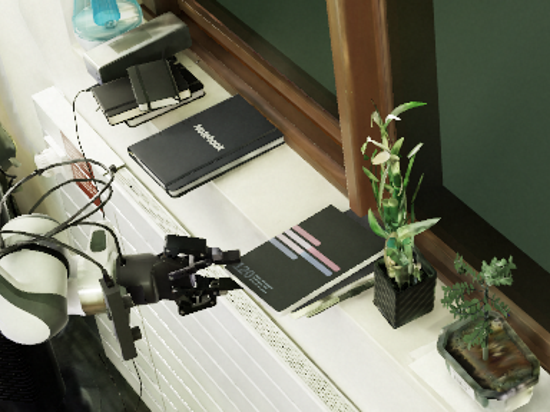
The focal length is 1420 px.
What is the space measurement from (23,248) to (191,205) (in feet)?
1.550

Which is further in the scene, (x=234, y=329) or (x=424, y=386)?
(x=234, y=329)

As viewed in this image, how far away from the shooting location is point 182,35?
2.388m

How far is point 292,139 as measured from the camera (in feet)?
7.186

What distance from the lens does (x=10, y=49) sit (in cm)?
290.5

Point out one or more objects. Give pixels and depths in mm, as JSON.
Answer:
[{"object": "book", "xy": [314, 265], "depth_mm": 1968}, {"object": "bamboo plant", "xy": [400, 305], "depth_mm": 1862}, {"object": "large dark notebook", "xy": [204, 153], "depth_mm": 2192}, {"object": "black notebook", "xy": [148, 95], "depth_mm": 2265}, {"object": "green plant", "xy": [473, 365], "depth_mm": 1758}]

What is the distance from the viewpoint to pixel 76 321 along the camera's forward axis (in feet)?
11.547

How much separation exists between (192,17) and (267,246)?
0.621 metres

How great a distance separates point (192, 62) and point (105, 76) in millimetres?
159

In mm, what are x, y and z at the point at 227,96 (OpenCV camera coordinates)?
(-79, -180, 2326)

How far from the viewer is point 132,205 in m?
2.431

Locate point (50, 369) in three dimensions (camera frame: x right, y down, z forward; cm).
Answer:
(-50.5, 36.9, 318.9)

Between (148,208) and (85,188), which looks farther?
(85,188)

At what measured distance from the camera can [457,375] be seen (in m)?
1.770

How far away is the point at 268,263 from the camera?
1.983 metres

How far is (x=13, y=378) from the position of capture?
122.50 inches

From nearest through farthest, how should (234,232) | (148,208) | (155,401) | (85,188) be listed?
1. (234,232)
2. (148,208)
3. (85,188)
4. (155,401)

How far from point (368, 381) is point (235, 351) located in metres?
0.382
